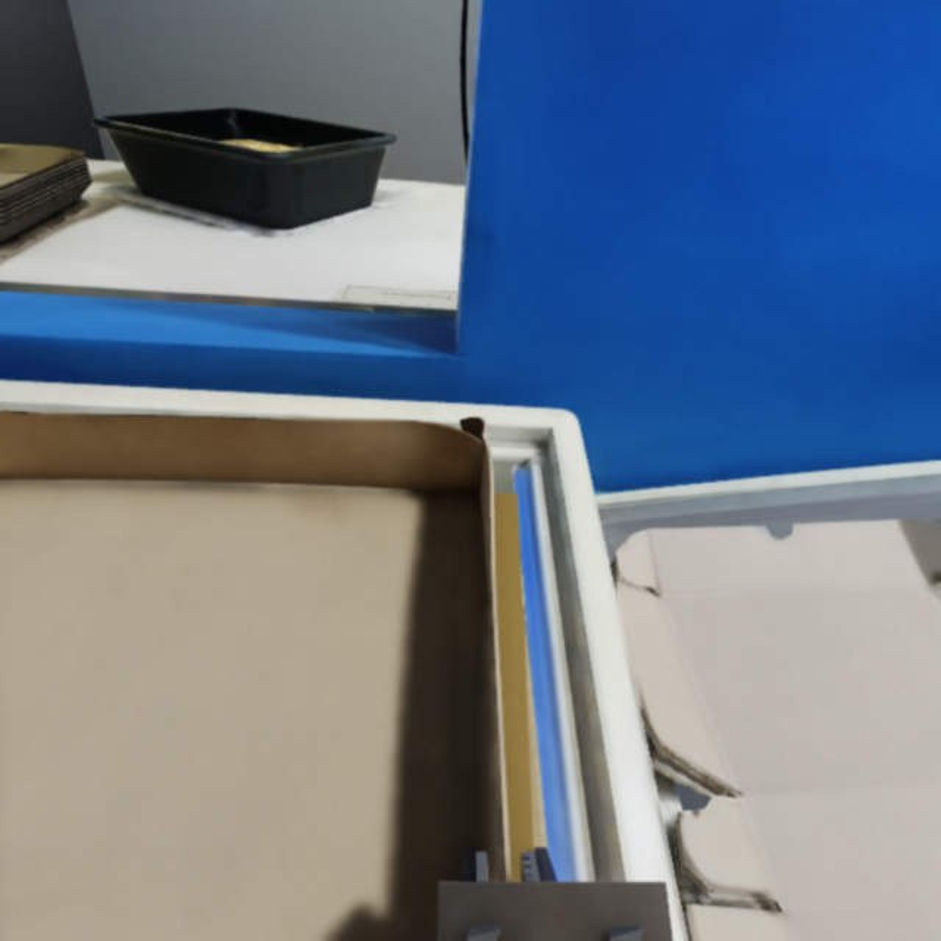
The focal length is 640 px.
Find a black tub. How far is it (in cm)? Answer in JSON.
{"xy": [180, 159], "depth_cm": 92.1}
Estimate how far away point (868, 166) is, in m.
0.49
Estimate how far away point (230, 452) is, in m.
0.32
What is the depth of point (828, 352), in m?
0.58
